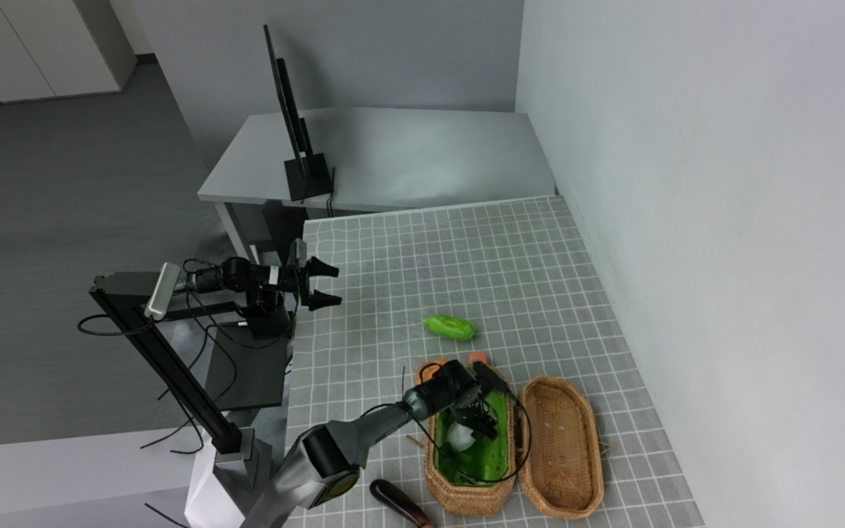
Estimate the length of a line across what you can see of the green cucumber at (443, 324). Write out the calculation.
Physical size ≈ 12.7 cm
Opposite edges: (423, 320), (473, 332)
Size in pixels = sqrt((473 - 423)^2 + (332 - 320)^2) = 51 px
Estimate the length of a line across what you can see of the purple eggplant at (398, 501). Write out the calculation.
Physical size ≈ 14.2 cm
Opposite edges: (370, 482), (433, 524)
Size in pixels = sqrt((433 - 370)^2 + (524 - 482)^2) = 76 px
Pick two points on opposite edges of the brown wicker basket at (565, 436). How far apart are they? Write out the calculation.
Physical size ≈ 27.4 cm
Opposite edges: (565, 381), (570, 519)
Size in pixels = sqrt((570 - 565)^2 + (519 - 381)^2) = 138 px
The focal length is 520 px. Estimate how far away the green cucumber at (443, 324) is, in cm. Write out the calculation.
Distance from the camera = focal length * physical size / size in pixels = 520 * 12.7 / 51 = 129.5 cm
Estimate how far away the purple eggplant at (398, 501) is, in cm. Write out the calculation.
Distance from the camera = focal length * physical size / size in pixels = 520 * 14.2 / 76 = 97.2 cm
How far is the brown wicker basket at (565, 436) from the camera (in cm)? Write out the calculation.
Distance from the camera = focal length * physical size / size in pixels = 520 * 27.4 / 138 = 103.2 cm
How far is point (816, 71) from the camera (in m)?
0.603
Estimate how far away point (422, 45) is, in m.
1.882
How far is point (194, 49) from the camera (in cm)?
181.5
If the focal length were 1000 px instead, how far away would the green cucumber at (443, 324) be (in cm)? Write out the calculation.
Distance from the camera = focal length * physical size / size in pixels = 1000 * 12.7 / 51 = 249.0 cm
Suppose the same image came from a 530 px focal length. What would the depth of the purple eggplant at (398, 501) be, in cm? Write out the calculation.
Distance from the camera = focal length * physical size / size in pixels = 530 * 14.2 / 76 = 99.0 cm
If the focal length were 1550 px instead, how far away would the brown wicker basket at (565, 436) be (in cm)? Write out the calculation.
Distance from the camera = focal length * physical size / size in pixels = 1550 * 27.4 / 138 = 307.8 cm
